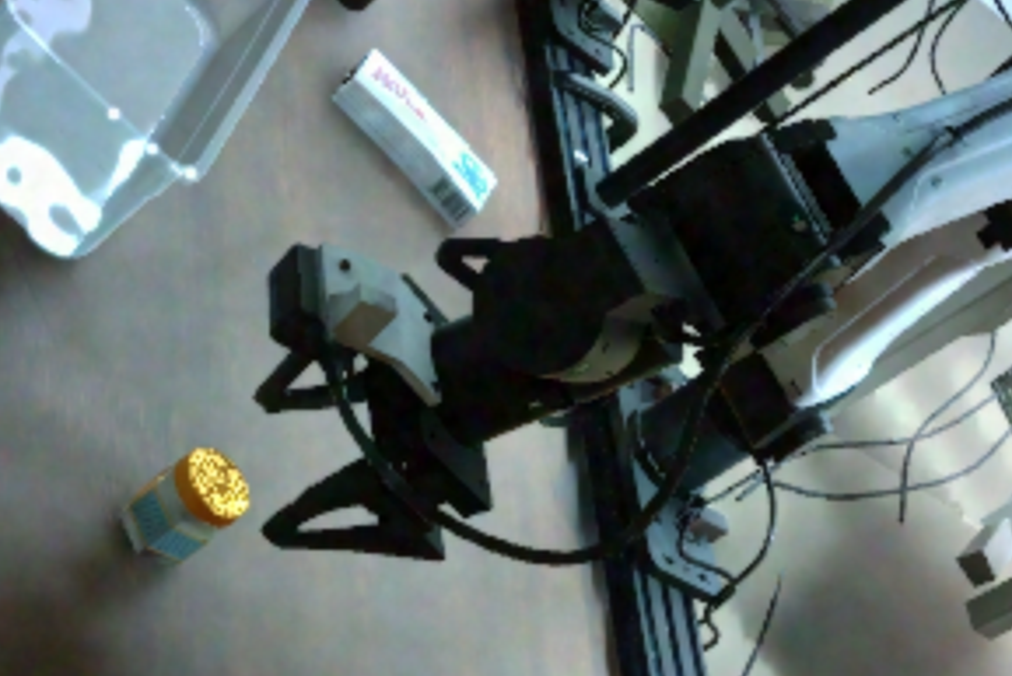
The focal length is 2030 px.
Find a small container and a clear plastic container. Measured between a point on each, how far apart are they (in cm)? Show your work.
Small container: at (148, 534), depth ~ 97.5 cm
Clear plastic container: at (22, 113), depth ~ 99.7 cm
Offset across the image ~ 21.5 cm
Depth offset = 99.7 - 97.5 = 2.2 cm
Distance = sqrt(offset across the image**2 + depth offset**2) = sqrt(21.5**2 + 2.2**2) = 21.6 cm
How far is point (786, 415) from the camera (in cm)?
121.4
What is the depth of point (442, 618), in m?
1.132
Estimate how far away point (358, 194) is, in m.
1.301
